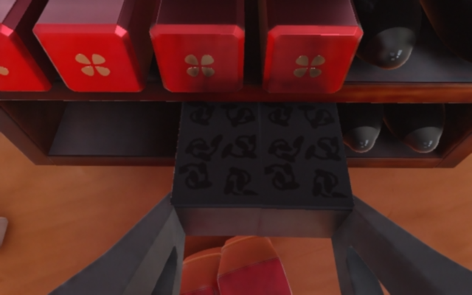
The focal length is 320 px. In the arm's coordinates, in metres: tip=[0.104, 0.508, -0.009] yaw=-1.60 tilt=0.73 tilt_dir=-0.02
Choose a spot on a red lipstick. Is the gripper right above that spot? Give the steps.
Red lipstick: at (204, 254)
Where the gripper would land: (256, 205)
Offset right in the image: about -0.022 m
Offset up in the image: about -0.025 m
Image right, in the arm's axes = (cos(yaw), sin(yaw)) = (cos(-1.60), sin(-1.60)) = (-0.029, -1.000)
Image up, in the arm's axes = (-sin(yaw), cos(yaw)) = (1.000, -0.029)
Move = offset right * image right + offset up * image up = -0.022 * (-0.029, -1.000) + (-0.025) * (1.000, -0.029) = (-0.024, 0.023) m
Target = tip + move = (0.104, 0.508) + (-0.024, 0.023) = (0.080, 0.531) m
Distance to move = sqrt((-0.024)^2 + 0.023^2) = 0.033 m
Lined up (within 0.02 m)? 0.033 >= 0.02, so no
